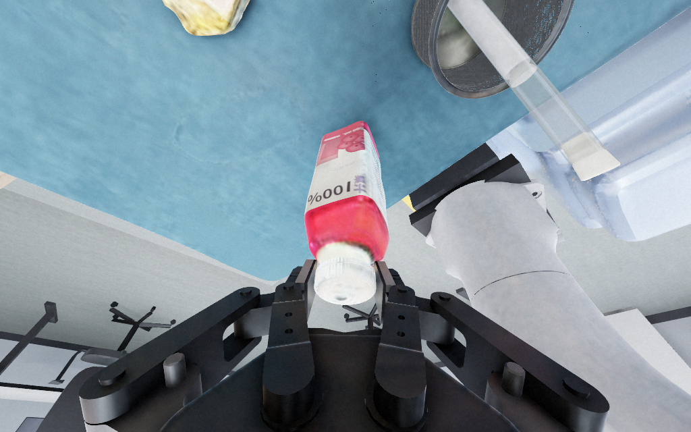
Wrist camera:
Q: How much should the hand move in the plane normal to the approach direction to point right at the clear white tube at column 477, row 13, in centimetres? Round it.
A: Aligning the claw with the clear white tube at column 477, row 13 in the end effector's frame takes 10 cm to the right and 19 cm up.
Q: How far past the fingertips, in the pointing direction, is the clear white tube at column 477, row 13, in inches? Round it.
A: 2 in in the pointing direction.
